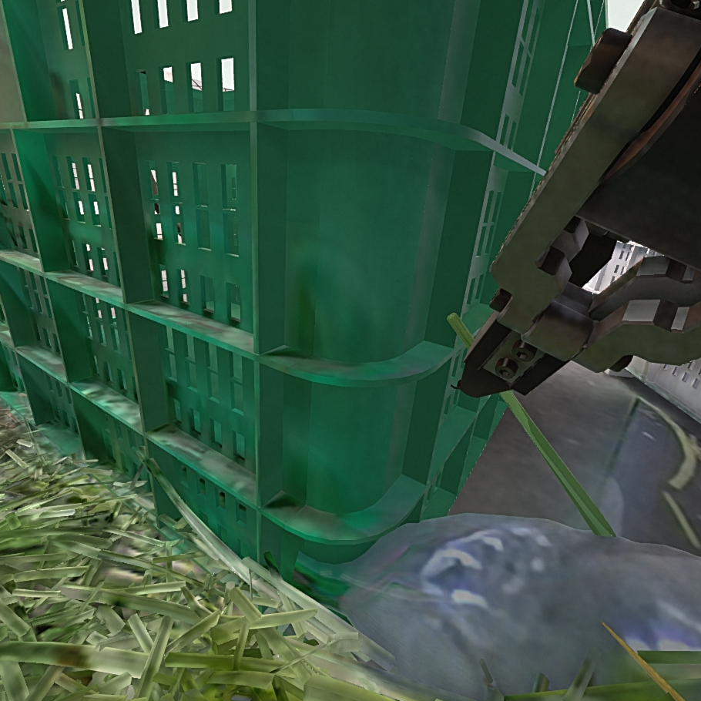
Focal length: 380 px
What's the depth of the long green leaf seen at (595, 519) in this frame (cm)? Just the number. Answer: 20.3
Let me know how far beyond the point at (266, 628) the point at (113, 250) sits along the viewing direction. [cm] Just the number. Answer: 6.5
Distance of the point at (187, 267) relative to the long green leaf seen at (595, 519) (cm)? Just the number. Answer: 24.5
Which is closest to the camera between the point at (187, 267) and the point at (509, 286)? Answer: point at (509, 286)
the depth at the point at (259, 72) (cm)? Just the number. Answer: 11.7
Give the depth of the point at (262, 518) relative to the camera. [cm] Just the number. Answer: 18.6
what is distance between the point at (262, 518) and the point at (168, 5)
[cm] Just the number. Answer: 21.9
